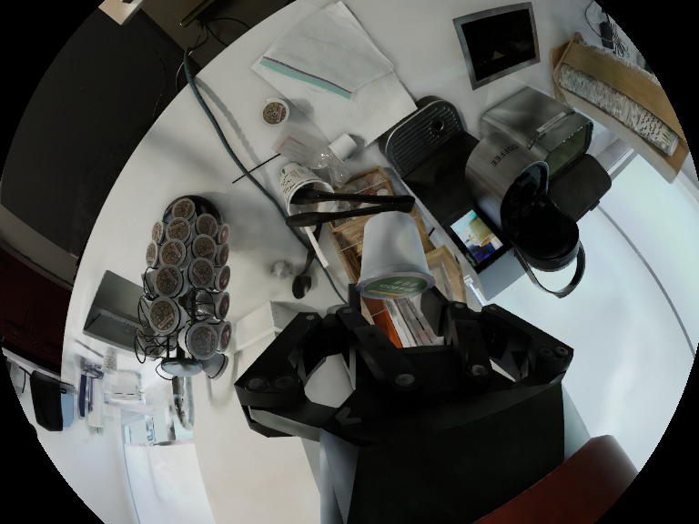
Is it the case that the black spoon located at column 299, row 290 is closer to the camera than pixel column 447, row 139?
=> No
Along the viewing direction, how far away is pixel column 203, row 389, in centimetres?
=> ~80.7 centimetres
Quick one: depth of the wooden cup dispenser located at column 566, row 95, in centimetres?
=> ~41.6 centimetres
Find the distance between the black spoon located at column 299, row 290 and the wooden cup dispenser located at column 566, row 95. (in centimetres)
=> ~107.9 centimetres
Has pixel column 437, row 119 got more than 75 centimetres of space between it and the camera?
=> No
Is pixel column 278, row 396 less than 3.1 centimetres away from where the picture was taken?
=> No
